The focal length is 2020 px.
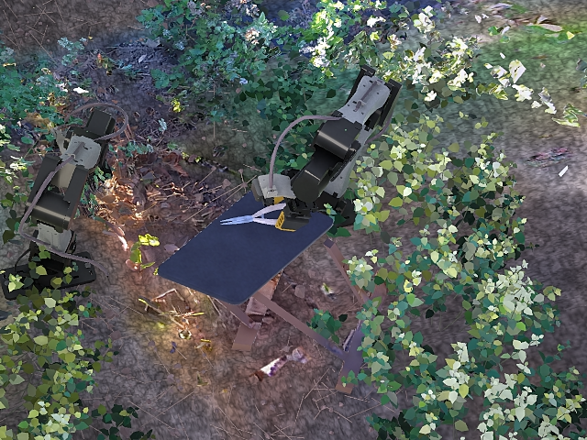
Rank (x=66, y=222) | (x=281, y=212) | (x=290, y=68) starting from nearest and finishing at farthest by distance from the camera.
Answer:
(x=66, y=222)
(x=281, y=212)
(x=290, y=68)

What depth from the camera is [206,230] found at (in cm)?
413.1

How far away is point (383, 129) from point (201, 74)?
43.1 centimetres

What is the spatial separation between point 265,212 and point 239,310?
0.243 meters

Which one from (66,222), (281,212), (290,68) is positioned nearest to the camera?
(66,222)

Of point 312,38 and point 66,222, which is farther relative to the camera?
point 312,38

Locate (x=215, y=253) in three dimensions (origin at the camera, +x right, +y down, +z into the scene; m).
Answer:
(-0.158, 0.068, 4.109)

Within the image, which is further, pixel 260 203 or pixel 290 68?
pixel 290 68

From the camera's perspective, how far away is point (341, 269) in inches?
167.12

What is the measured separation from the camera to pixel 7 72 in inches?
169.97

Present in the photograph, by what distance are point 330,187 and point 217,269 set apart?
35.9 centimetres

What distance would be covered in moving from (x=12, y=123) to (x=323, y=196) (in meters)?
0.684

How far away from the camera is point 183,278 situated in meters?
4.069

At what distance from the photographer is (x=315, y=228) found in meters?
4.176

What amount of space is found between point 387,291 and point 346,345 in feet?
0.518

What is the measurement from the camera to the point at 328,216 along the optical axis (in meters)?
4.196

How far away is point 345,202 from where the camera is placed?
14.340 ft

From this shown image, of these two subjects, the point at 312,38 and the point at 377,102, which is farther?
the point at 312,38

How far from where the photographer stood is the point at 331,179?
396.7cm

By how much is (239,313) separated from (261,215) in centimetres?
24.1

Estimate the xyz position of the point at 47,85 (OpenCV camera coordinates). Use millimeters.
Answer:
(-510, -278, 4175)

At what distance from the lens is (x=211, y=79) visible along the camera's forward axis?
14.347 ft

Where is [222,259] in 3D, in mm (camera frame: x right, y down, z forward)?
(-145, 81, 4104)
